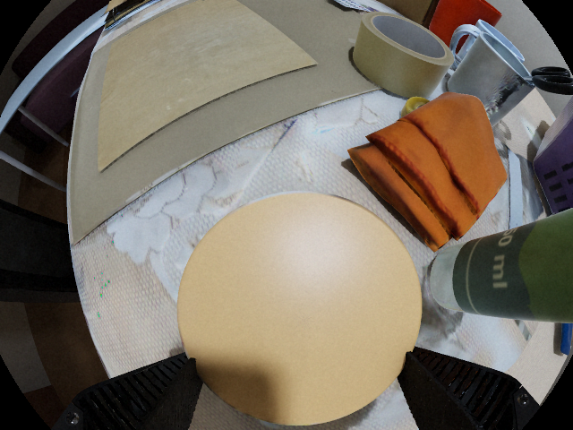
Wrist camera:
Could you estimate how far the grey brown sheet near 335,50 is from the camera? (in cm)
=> I'd estimate 18.3 centimetres.
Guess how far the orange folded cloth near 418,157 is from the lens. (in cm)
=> 11.8 centimetres, roughly.
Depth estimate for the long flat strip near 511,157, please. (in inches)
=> Depth: 6.0 inches.
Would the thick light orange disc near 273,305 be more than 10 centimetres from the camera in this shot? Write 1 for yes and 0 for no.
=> 0
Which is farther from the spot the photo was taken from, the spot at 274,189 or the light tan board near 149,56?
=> The light tan board near 149,56.
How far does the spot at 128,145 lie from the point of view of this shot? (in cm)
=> The depth is 15.3 centimetres.
